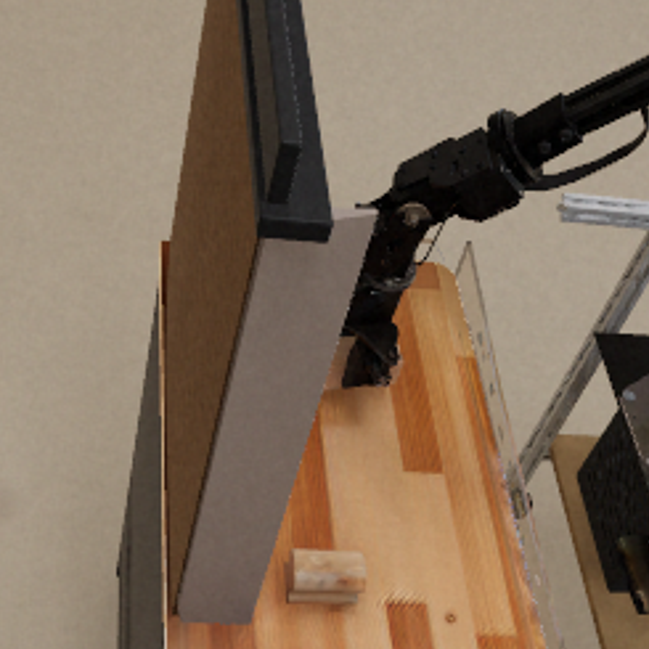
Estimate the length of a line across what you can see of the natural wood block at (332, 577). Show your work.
True size ~ 5.4 cm
Opposite edges: (283, 575), (364, 579)
Size in pixels = sqrt((364 - 283)**2 + (579 - 575)**2) = 81 px
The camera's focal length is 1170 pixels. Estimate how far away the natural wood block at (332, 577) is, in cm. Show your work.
Distance = focal length * true size / size in pixels = 1170 * 5.4 / 81 = 78.0 cm
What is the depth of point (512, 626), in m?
0.81
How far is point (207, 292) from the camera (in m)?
0.66
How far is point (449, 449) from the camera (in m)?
0.90
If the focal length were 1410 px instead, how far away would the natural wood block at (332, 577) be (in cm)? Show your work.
Distance = focal length * true size / size in pixels = 1410 * 5.4 / 81 = 94.0 cm
